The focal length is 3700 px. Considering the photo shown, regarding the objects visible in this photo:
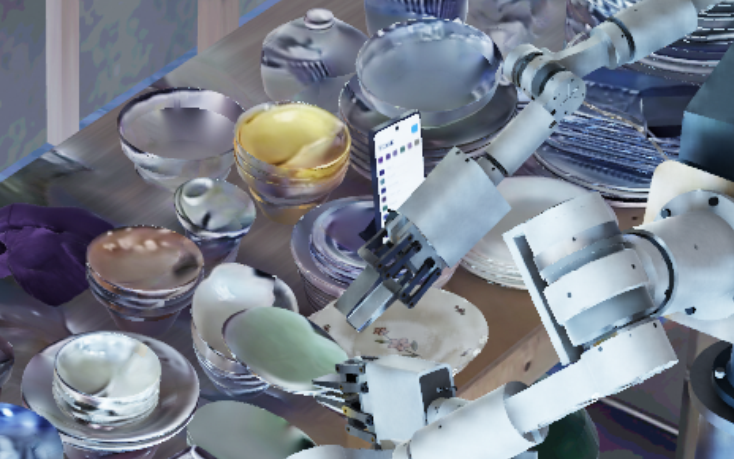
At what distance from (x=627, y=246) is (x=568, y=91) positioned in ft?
2.580

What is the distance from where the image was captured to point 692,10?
406.0cm

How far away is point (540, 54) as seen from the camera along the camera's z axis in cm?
402.2

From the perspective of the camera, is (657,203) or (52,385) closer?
(657,203)

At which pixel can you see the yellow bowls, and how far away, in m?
[290, 147], 4.396 m

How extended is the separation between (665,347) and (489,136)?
121.7 centimetres

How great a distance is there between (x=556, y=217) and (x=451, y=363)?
0.865 metres

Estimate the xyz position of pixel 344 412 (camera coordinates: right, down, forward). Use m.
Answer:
(-0.024, 0.189, 3.827)

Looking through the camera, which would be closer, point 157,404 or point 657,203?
point 657,203

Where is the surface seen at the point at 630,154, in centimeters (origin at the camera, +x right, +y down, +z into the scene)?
(31.6, -9.0, 444.5)

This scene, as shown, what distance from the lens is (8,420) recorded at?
389.2cm

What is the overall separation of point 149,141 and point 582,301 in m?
1.407

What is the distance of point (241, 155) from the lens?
4.333 meters

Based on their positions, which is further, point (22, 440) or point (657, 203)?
point (22, 440)

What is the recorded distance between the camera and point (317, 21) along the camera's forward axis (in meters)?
4.514

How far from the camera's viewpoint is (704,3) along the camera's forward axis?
4079 millimetres

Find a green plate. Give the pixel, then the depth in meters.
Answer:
(263, 348), 3.944 meters

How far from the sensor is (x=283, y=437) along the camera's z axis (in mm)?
4010

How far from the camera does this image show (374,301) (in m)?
3.967

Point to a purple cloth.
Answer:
(27,230)

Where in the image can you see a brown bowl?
(127, 268)
